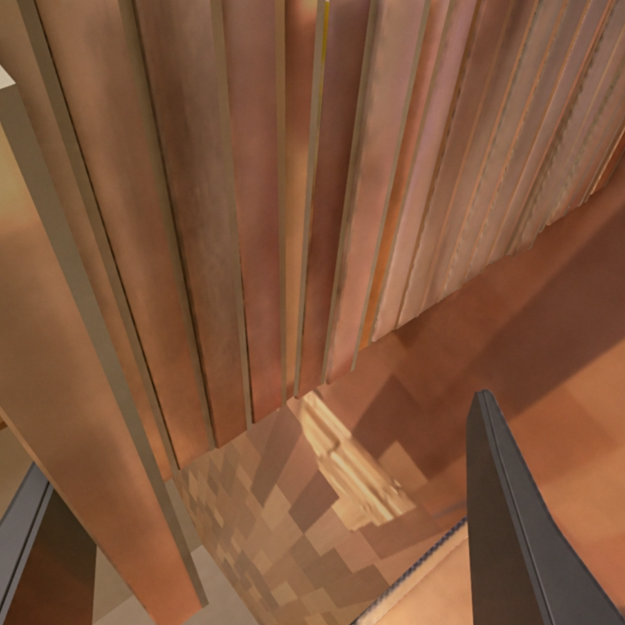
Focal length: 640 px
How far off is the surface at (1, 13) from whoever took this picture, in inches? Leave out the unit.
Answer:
3.0
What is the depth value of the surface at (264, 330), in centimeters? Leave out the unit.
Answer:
17.3
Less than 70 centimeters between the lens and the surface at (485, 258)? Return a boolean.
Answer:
true
